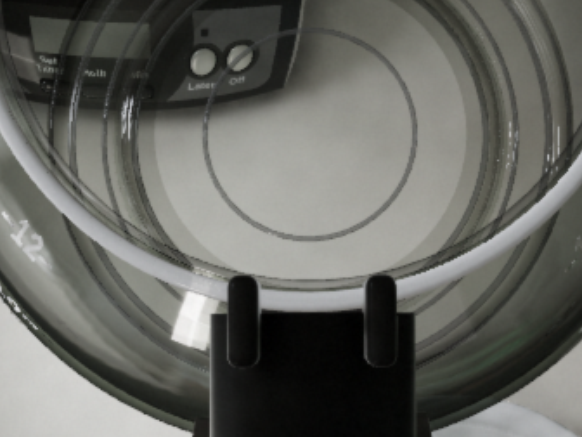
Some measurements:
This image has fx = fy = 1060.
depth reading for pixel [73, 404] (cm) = 39
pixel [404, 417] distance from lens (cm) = 14
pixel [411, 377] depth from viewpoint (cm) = 15
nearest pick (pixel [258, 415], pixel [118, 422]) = pixel [258, 415]
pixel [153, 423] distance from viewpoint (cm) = 39
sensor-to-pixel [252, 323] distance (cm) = 14
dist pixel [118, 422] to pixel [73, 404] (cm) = 2
